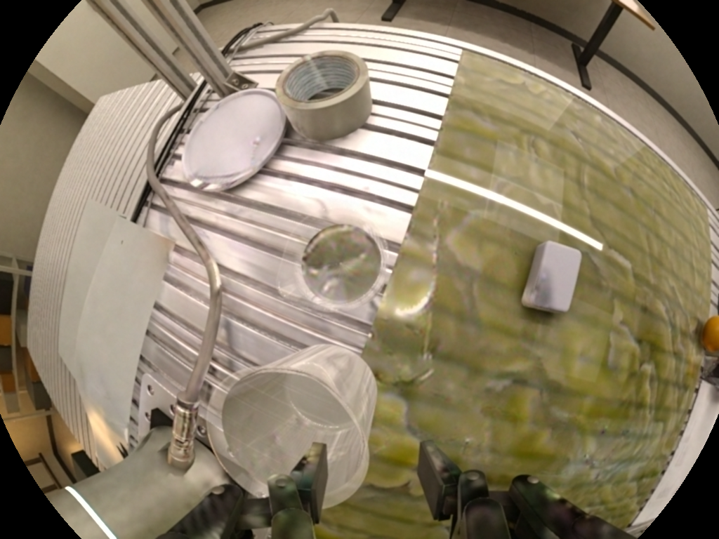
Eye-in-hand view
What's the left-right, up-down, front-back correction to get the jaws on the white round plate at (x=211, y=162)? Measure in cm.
left: 18.6 cm, up: 24.0 cm, forward: 13.6 cm
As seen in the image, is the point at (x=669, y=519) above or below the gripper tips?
below
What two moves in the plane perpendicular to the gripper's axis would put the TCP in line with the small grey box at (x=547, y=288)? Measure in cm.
right: 16.4 cm, up: 8.4 cm
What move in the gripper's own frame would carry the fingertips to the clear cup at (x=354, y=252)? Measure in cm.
left: 1.0 cm, up: 11.2 cm, forward: 7.0 cm
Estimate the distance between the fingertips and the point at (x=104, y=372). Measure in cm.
38.0 cm
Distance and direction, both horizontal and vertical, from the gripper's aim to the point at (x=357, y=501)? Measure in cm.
left: 0.8 cm, down: 14.5 cm
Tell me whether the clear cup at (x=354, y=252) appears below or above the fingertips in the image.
above
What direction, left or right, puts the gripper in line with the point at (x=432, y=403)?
right
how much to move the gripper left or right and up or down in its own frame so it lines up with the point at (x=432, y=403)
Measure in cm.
right: 6.2 cm, down: 2.0 cm
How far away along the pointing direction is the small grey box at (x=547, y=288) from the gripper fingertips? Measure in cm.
8.4 cm
